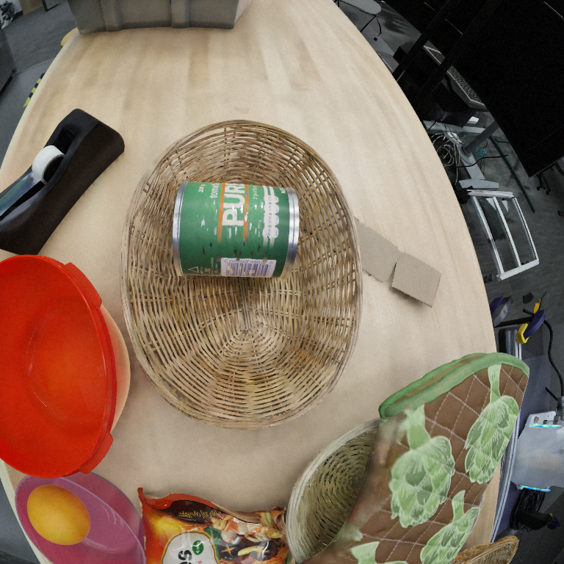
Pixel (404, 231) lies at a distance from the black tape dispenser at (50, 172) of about fourteen inches.
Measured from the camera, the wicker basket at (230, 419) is six inches away.
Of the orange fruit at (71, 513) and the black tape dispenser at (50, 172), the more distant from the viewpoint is the black tape dispenser.
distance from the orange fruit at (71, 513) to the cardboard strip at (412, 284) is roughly fourteen inches
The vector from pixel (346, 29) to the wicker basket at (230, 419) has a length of twenty-seven inches.
